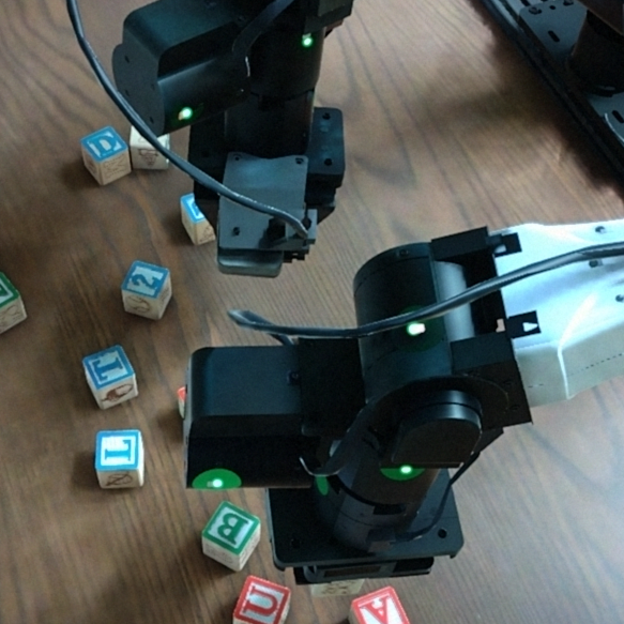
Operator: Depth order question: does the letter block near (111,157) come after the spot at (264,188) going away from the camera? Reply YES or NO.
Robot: YES.
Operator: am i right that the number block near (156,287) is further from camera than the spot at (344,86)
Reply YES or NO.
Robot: NO.
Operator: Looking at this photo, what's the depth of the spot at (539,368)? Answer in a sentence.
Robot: The estimated depth of the spot at (539,368) from the camera is 41 cm.
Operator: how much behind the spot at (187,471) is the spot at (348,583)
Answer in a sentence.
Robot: The additional distance from the camera to the spot at (348,583), beyond the spot at (187,471), is 17 cm.
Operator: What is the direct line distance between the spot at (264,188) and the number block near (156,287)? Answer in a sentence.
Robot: A string stretched from the spot at (264,188) to the number block near (156,287) would measure 19 cm.
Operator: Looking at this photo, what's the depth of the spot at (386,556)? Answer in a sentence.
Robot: The photo places the spot at (386,556) at a depth of 56 cm.
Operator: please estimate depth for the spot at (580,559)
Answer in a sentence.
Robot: The distance from the camera to the spot at (580,559) is 75 cm.
